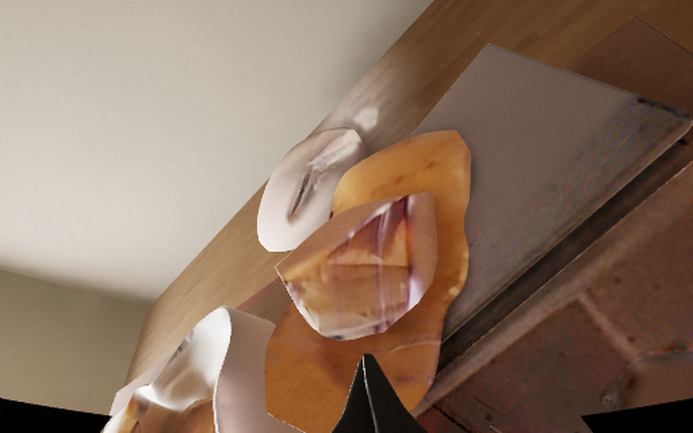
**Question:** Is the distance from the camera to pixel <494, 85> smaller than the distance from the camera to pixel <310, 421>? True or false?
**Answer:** false

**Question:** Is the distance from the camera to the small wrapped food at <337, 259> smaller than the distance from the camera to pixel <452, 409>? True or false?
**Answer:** false

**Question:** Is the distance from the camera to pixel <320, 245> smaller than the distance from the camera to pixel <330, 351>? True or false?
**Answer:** false

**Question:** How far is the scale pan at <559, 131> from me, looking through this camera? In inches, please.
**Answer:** 11.3 inches

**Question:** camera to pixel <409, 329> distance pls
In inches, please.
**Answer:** 12.2 inches

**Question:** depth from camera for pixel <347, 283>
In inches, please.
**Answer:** 13.1 inches

